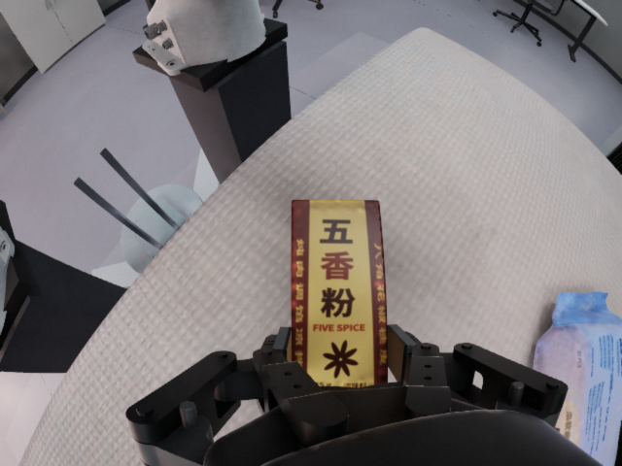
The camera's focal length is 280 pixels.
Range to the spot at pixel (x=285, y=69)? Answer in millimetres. 406
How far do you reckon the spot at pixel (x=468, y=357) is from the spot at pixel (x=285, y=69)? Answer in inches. 18.0
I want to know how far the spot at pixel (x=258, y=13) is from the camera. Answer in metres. 0.303
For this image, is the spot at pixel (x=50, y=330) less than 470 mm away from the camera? Yes
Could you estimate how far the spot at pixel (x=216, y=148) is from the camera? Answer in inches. 19.7
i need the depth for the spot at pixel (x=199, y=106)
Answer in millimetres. 394
